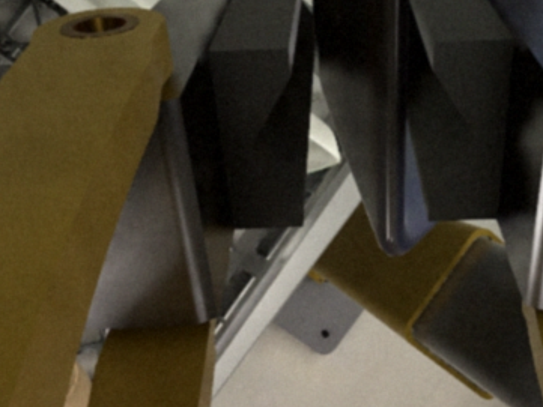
pixel (x=279, y=326) vs pixel (x=194, y=247), which is further away -> pixel (x=279, y=326)
How far is pixel (x=333, y=233) from where the picture was taken? [mm] Leave out the unit. -> 655
Estimate depth: pixel (x=497, y=56). [mm] Leave out the unit. -> 64
pixel (x=188, y=262) or pixel (x=257, y=365) nearer to camera -> pixel (x=188, y=262)
How far into the scene is pixel (x=348, y=229), counting from the camera? [mm] Leave out the unit. -> 1089
What is the distance between pixel (x=497, y=56) and pixel (x=333, y=233), measured point to point? [mm] Leave out the unit. -> 594
Measure the straight-line distance from pixel (x=188, y=262) to pixel (x=279, y=326). [mm] Leave out the unit. -> 1497
